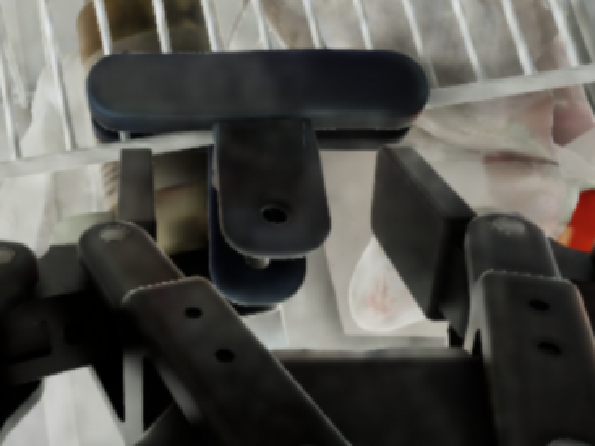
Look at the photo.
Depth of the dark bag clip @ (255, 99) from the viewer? ~7.1 in.
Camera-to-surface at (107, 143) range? ~7.2 in.
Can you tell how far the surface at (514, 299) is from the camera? ~4.1 in.
